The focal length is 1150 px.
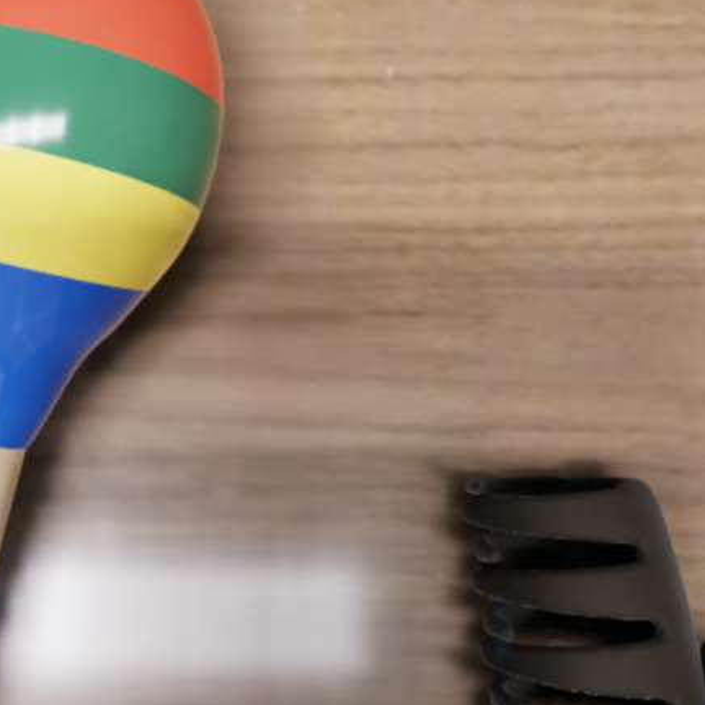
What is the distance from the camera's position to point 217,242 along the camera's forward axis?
222 mm

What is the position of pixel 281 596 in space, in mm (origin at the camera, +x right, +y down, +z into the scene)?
(-14, 45, 218)

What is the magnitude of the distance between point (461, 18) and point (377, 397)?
8.0 cm

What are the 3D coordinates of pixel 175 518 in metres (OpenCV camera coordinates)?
(-0.033, 0.031, 0.215)

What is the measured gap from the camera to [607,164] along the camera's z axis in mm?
237

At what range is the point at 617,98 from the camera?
23.9cm

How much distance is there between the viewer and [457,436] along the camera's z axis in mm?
226

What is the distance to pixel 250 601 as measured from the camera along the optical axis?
21.7 centimetres

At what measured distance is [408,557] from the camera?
0.223 m

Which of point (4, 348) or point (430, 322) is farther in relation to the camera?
point (430, 322)

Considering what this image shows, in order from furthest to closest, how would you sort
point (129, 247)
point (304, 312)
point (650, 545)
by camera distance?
point (304, 312), point (650, 545), point (129, 247)

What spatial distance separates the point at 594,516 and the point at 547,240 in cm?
6.1

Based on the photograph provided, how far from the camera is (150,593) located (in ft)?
0.700

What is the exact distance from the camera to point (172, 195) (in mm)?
177

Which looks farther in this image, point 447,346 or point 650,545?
point 447,346

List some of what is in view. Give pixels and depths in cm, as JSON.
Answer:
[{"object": "colourful maraca", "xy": [35, 56], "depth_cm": 16.1}]

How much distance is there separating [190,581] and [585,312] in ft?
0.307
